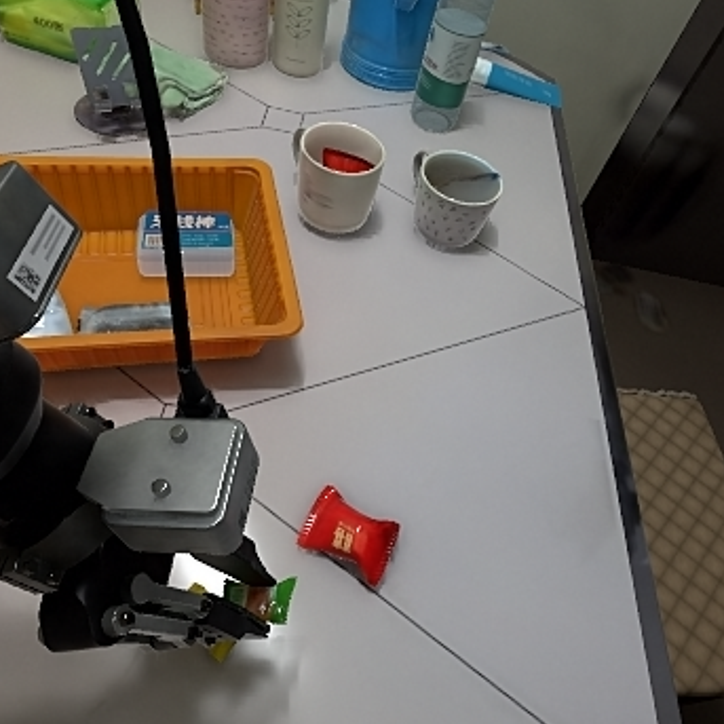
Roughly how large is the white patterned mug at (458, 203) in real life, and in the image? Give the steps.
True size ≈ 9.8 cm
Endpoints: (458, 151), (458, 246)
Size in the image = 246 - 151 = 95 px
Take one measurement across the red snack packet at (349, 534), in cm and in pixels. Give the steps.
True size ≈ 6.4 cm
Endpoints: (308, 512), (390, 556)
Size in the image = sqrt((390 - 308)^2 + (556 - 512)^2) = 93 px
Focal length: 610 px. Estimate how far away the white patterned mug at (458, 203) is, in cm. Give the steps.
Distance = focal length * true size / size in the image = 610 * 9.8 / 95 = 62.9 cm
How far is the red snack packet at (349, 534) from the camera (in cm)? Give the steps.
Distance = focal length * true size / size in the image = 610 * 6.4 / 93 = 42.0 cm
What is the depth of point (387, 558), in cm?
41.1
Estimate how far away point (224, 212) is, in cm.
56.8
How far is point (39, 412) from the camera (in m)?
0.196
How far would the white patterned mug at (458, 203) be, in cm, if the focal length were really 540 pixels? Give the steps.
Distance = focal length * true size / size in the image = 540 * 9.8 / 95 = 55.7 cm
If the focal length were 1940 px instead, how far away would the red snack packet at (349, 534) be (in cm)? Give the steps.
Distance = focal length * true size / size in the image = 1940 * 6.4 / 93 = 133.5 cm
